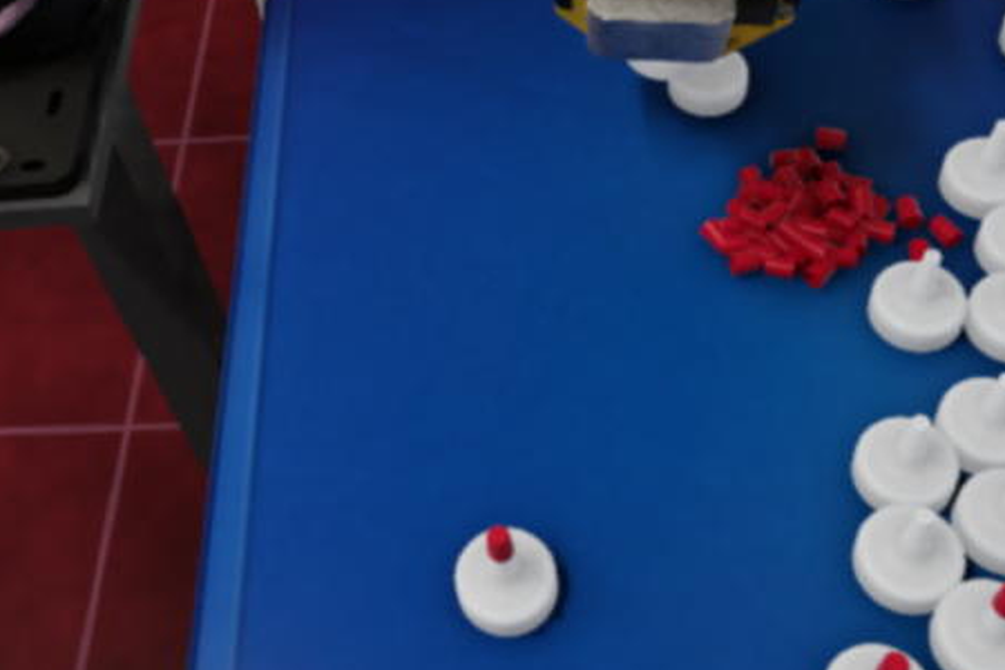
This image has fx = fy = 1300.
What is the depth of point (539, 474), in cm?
44.2
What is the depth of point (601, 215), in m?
0.51
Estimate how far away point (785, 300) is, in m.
0.47
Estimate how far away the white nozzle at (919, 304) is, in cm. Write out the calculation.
Physical size ≈ 3.3 cm
Endpoints: (873, 328), (959, 284)
Size in pixels = √((959 − 873)² + (328 − 284)²) = 97 px
Distance = focal length × physical size / size in pixels = 1300 × 3.3 / 97 = 44.2 cm
